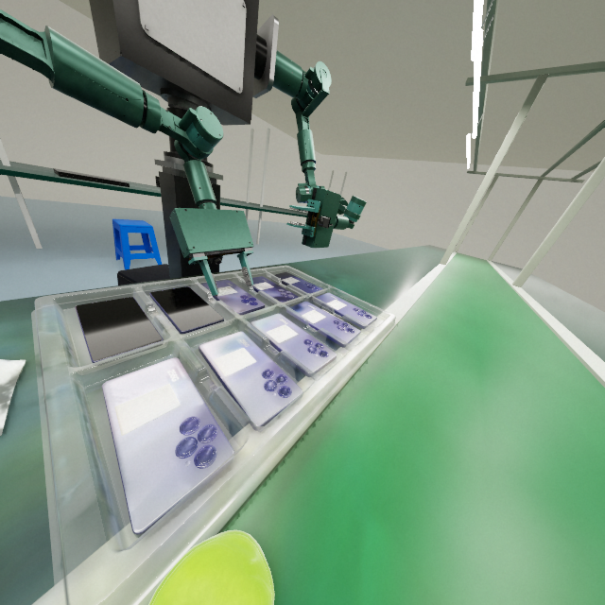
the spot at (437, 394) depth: 34.9cm
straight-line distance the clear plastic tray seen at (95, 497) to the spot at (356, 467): 23.0cm
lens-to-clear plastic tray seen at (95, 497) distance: 14.2cm
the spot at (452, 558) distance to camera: 17.5cm
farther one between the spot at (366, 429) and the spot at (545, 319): The spot at (545, 319)
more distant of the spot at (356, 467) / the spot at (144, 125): The spot at (144, 125)
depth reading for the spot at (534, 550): 19.1cm
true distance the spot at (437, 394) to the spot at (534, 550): 17.6cm
